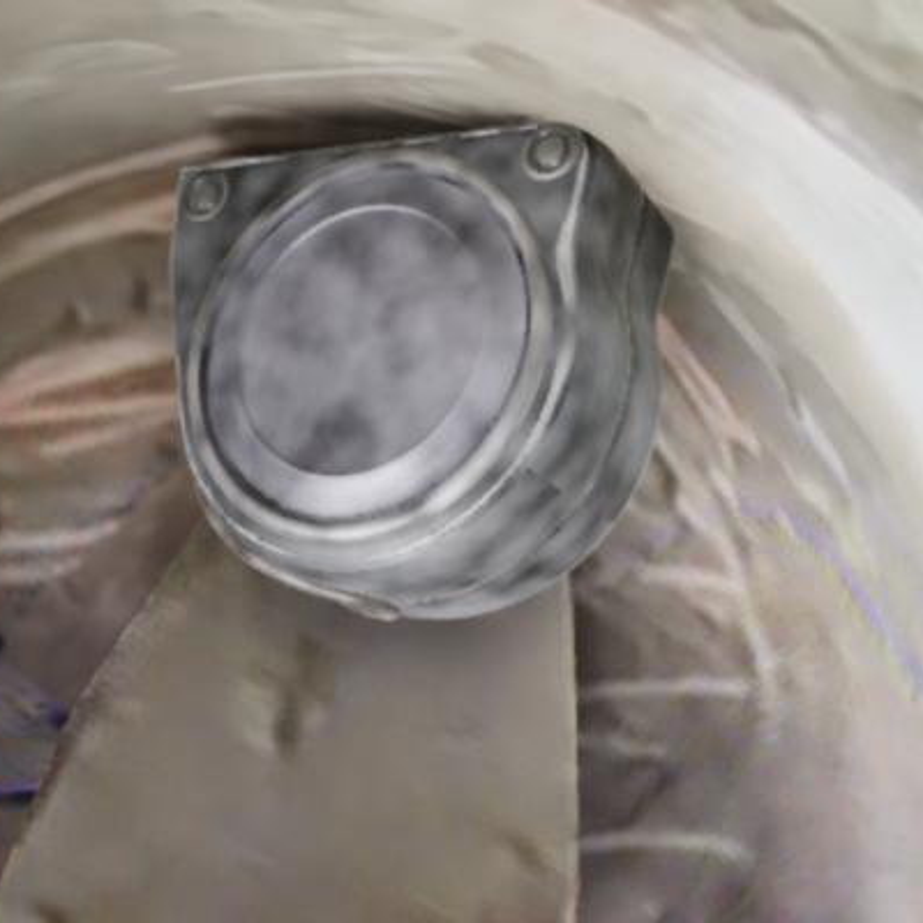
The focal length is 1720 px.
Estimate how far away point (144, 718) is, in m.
0.258
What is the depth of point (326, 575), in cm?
23.4
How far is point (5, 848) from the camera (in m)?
0.307
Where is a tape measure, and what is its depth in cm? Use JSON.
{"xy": [437, 282], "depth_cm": 23.4}
